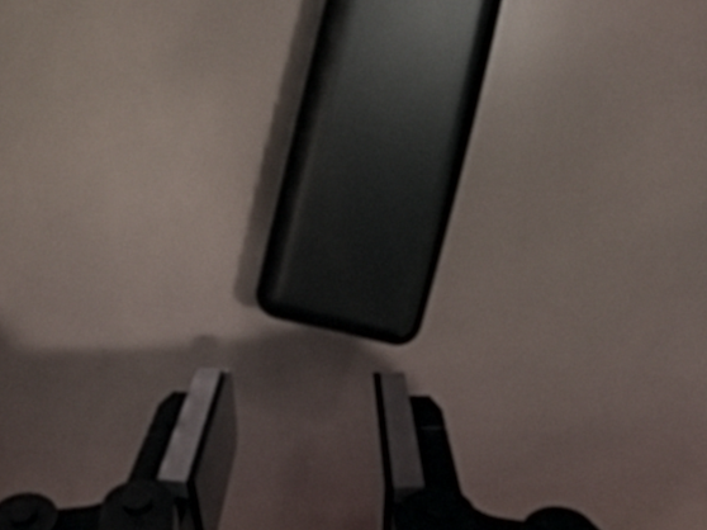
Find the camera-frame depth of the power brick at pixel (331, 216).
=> 5.7 inches.
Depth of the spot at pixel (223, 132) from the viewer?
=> 9.0 inches.
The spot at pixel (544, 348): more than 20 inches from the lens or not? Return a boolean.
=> False
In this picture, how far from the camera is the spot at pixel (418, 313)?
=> 5.9 inches.
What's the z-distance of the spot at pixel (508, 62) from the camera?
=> 8.9 inches.
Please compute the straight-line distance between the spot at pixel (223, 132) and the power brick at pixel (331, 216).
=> 3.9 inches.
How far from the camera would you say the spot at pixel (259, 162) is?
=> 9.1 inches.
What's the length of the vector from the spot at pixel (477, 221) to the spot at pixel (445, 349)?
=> 1.9 inches.
